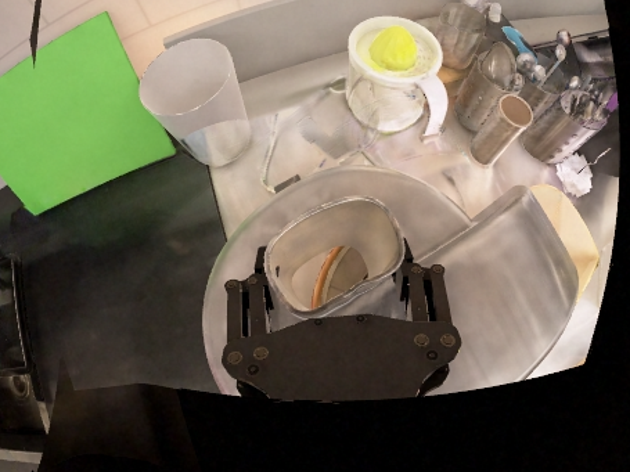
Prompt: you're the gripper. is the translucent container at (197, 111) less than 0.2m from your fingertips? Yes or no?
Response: no

